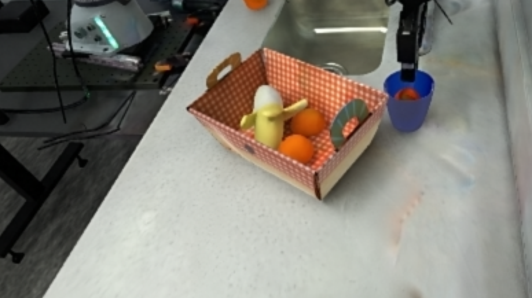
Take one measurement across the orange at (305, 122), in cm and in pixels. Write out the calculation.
Actual size ≈ 5.5 cm
Edges: (291, 122), (325, 122)
Size in pixels = 325 − 291 = 34 px
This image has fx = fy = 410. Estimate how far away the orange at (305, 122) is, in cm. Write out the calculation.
Depth = focal length × actual size / size in pixels = 410 × 5.5 / 34 = 66.3 cm
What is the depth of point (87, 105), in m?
0.955
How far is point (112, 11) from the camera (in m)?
0.949
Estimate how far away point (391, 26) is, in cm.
87.0
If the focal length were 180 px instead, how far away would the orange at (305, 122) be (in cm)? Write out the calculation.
Depth = focal length × actual size / size in pixels = 180 × 5.5 / 34 = 29.1 cm
